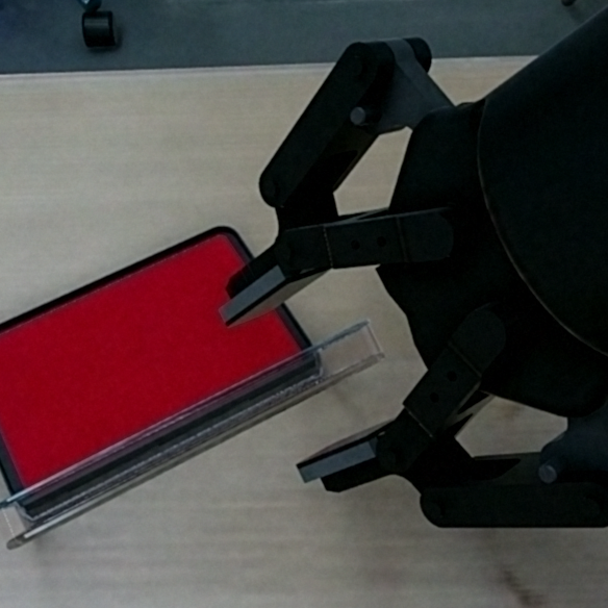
What's the camera's distance to the point at (335, 425)?
Answer: 357mm
What's the camera's distance to the point at (98, 371)?
Answer: 360mm
What's the camera's distance to the point at (269, 123)?
Answer: 442mm
What's the camera's distance to the point at (517, 32)?
Answer: 1496mm
What's the camera's distance to the point at (560, 218)?
Answer: 182mm
What's the camera's distance to the point at (202, 458)?
Answer: 349mm
Tell me how far it is between the point at (202, 458) and the point at (475, 243).
Answer: 165mm
Can you tell how far the point at (475, 243) is from the camera?
Answer: 226mm
